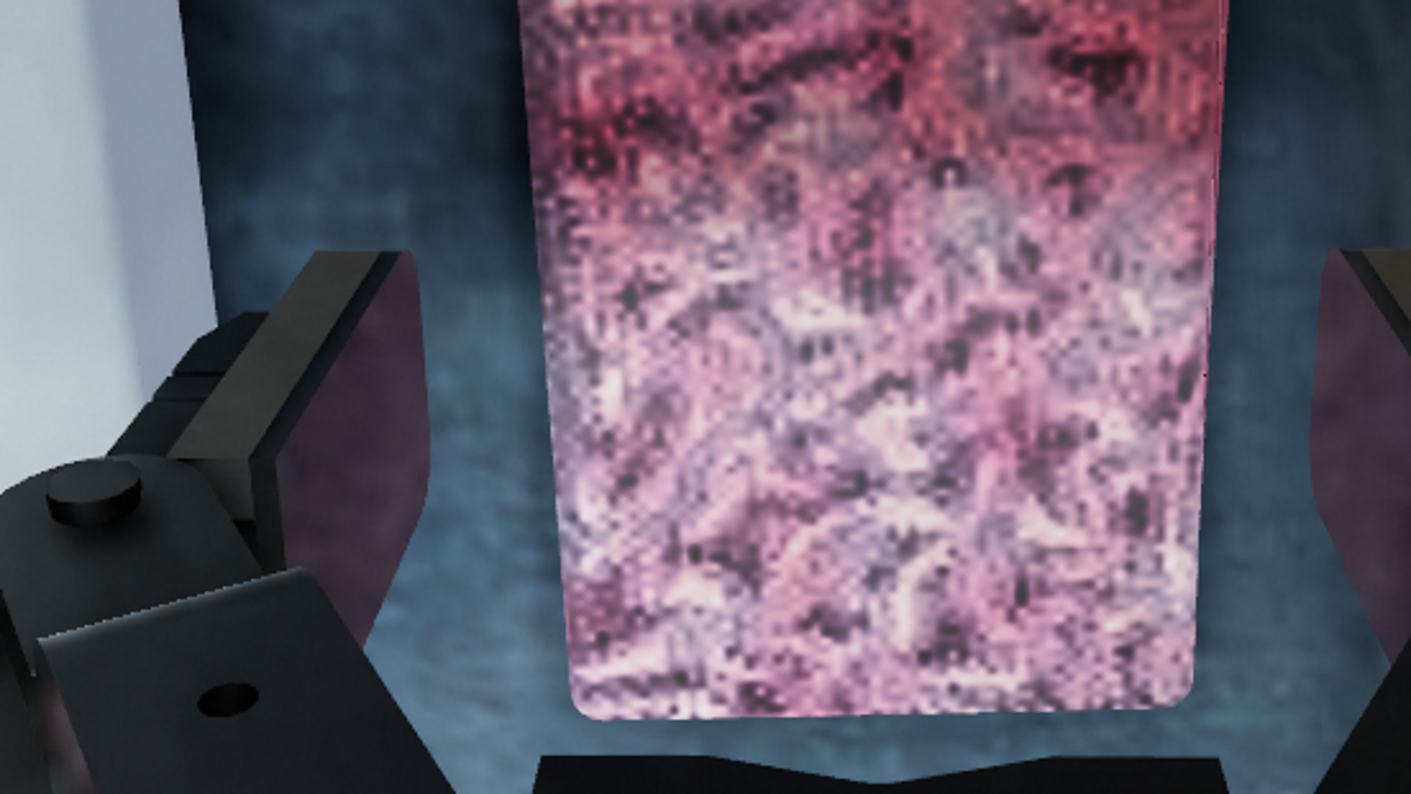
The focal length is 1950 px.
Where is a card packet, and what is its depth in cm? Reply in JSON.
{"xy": [846, 439], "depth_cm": 17.5}
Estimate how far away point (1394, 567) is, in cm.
13.2
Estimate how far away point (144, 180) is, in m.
0.158
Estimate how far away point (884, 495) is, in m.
0.177
